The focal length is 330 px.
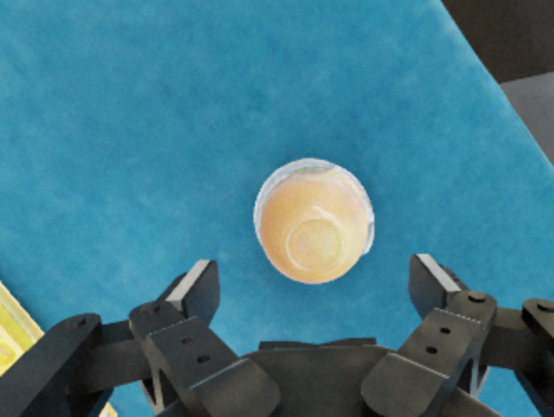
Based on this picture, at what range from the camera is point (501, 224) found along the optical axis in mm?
238

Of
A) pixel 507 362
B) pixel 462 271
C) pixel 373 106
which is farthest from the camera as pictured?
pixel 462 271

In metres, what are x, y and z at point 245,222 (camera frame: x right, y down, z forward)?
(-0.021, 0.011, 0.259)

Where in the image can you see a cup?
(314,226)

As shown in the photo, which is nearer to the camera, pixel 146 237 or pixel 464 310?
pixel 464 310

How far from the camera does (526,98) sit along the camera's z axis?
65.5cm

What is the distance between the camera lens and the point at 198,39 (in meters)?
0.231

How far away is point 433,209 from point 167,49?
0.723 feet

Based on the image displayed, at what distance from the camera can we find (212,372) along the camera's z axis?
0.071 metres

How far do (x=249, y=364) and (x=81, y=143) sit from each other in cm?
24.1

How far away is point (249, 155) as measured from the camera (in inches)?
9.69

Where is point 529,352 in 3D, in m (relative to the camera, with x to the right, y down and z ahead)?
(0.075, 0.042, 0.088)

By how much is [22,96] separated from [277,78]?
0.173 m

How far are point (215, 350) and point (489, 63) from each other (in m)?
0.449

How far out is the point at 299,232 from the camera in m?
0.195

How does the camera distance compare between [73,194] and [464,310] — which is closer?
[464,310]

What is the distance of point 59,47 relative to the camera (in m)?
0.242

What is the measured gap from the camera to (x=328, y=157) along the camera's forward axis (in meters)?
0.240
